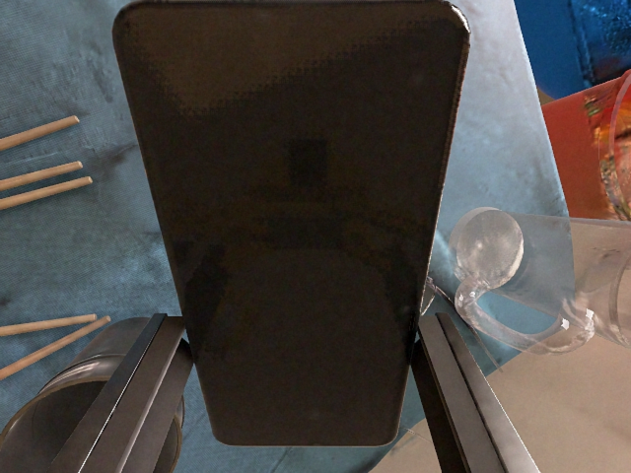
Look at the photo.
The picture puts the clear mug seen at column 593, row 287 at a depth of 203 millimetres.
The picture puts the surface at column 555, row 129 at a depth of 566 millimetres.
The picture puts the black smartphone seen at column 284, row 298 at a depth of 107 millimetres.
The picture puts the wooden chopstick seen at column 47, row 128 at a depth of 222 millimetres.
